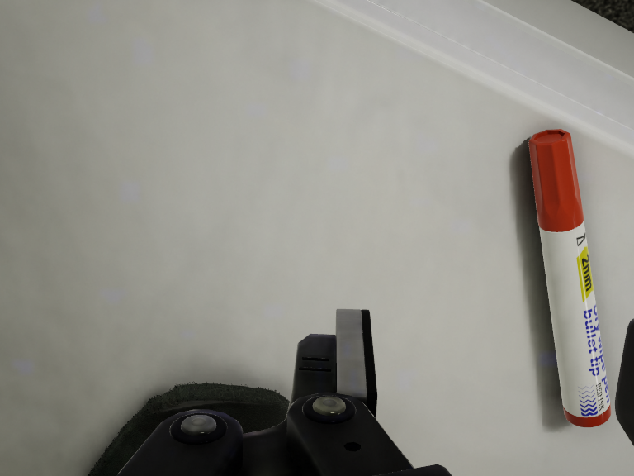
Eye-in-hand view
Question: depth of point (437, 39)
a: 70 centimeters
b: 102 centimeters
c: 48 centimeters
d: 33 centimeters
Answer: d

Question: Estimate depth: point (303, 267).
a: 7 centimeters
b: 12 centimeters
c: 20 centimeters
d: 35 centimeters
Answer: d

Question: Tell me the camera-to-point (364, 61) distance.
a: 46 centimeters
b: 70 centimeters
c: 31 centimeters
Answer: c

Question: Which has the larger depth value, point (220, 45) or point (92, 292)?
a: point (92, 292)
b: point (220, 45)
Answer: a

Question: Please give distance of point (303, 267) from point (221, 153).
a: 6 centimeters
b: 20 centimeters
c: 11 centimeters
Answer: a

